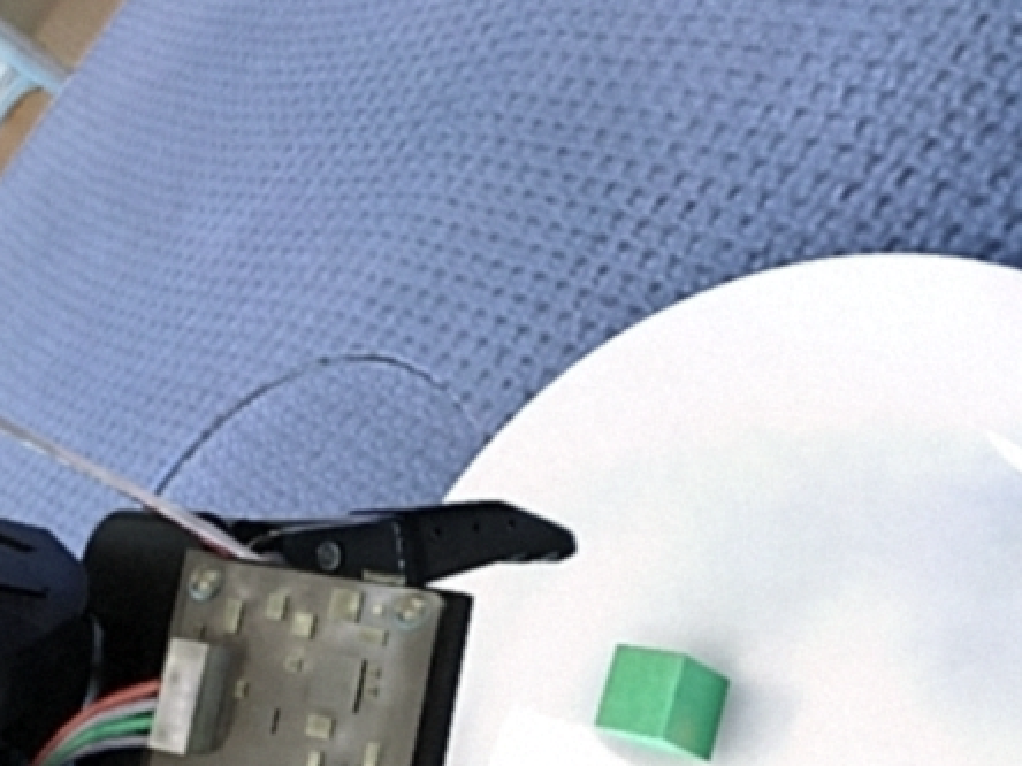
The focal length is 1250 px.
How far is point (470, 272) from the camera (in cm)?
43.4
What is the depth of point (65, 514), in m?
0.554
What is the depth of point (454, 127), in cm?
48.1
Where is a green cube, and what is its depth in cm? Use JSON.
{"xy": [634, 705], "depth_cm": 28.3}
